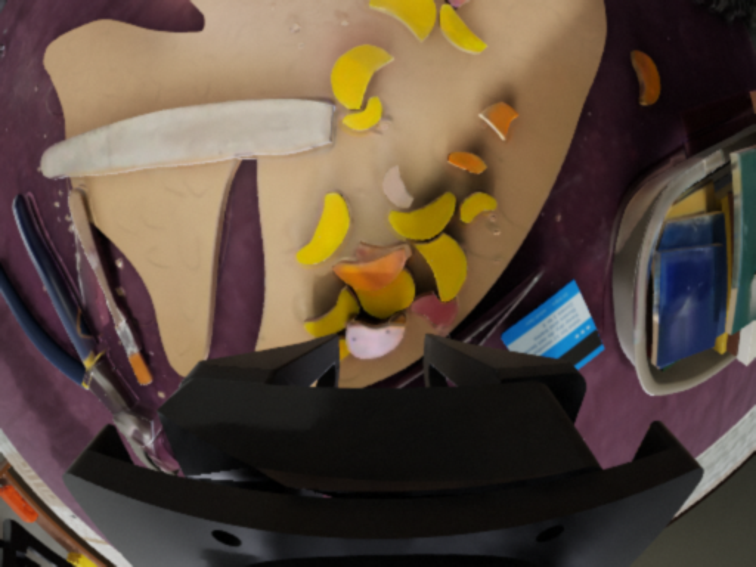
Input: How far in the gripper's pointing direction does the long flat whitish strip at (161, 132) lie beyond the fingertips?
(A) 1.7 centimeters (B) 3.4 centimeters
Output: (A) 1.7 centimeters
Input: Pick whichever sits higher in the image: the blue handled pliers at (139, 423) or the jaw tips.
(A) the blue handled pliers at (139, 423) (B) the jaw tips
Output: (B) the jaw tips
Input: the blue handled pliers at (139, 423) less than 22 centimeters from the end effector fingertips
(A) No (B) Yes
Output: (B) Yes
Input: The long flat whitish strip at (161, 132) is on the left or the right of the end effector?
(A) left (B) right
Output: (A) left
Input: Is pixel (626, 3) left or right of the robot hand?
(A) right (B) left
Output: (A) right
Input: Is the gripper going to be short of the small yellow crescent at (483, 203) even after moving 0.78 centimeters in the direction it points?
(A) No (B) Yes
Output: (B) Yes
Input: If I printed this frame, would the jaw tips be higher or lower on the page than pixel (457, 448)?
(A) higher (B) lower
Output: (A) higher
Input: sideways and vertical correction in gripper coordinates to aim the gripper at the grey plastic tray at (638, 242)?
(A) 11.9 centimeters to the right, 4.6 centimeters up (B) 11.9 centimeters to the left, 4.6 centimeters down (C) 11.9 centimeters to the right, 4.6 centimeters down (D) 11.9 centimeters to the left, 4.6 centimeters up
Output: (A) 11.9 centimeters to the right, 4.6 centimeters up
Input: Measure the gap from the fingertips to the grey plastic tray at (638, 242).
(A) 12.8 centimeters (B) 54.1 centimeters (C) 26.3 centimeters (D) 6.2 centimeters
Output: (A) 12.8 centimeters
